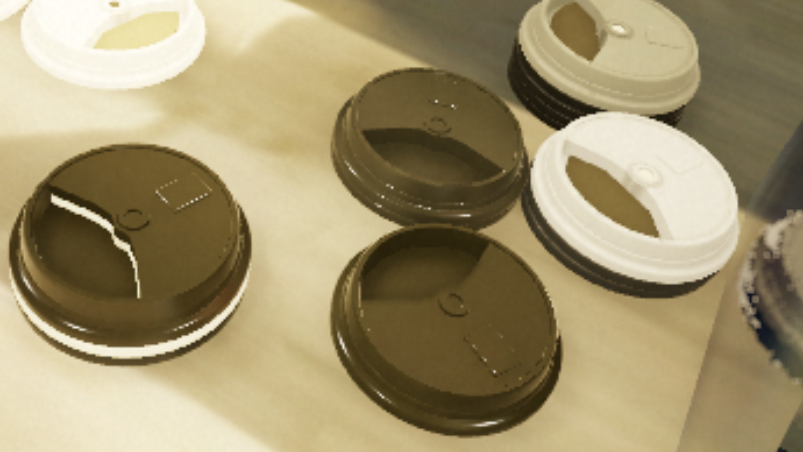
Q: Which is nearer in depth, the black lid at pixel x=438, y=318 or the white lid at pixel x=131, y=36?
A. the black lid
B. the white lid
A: A. the black lid
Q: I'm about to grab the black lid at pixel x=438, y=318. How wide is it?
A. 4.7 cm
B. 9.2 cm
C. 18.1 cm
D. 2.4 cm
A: B. 9.2 cm
